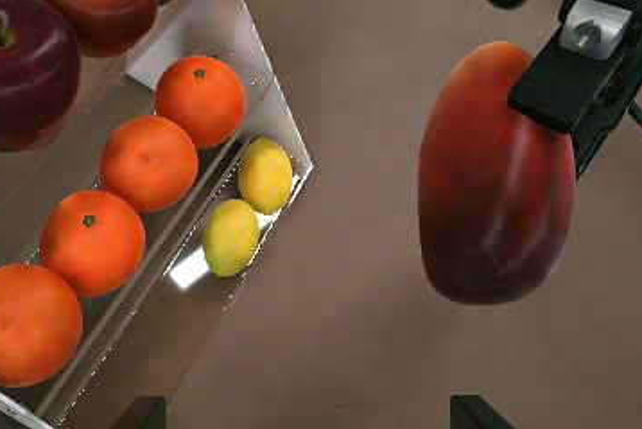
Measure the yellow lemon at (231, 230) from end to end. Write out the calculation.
True size ≈ 7.3 cm
Endpoints: (231, 199), (231, 274)
Apparent size = 274 - 199 = 75 px
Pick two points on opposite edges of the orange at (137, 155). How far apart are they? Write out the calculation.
True size ≈ 7.0 cm
Endpoints: (110, 136), (188, 190)
Apparent size = sqrt((188 - 110)^2 + (190 - 136)^2) = 95 px
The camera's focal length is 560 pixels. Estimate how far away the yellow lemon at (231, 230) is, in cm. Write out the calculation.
Distance from the camera = focal length * true size / apparent size = 560 * 7.3 / 75 = 54.5 cm
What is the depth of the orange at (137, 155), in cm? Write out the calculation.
Distance from the camera = focal length * true size / apparent size = 560 * 7.0 / 95 = 41.3 cm
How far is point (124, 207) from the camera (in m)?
0.407
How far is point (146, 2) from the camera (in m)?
0.366
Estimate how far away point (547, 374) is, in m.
0.631
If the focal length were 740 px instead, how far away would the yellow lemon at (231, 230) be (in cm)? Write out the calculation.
Distance from the camera = focal length * true size / apparent size = 740 * 7.3 / 75 = 72.0 cm
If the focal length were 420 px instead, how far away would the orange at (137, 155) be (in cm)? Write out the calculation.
Distance from the camera = focal length * true size / apparent size = 420 * 7.0 / 95 = 30.9 cm
